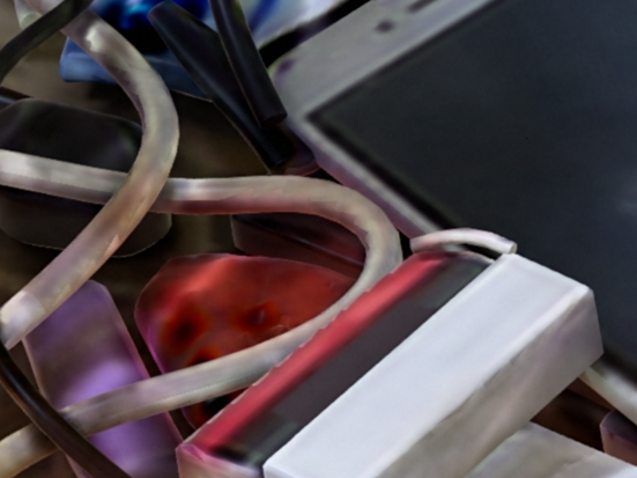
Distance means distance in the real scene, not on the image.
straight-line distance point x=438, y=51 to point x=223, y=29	34 millimeters
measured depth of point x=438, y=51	656 millimeters
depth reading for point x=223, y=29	653 millimeters
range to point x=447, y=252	591 millimeters
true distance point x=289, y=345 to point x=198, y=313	38 millimeters
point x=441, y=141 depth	640 millimeters
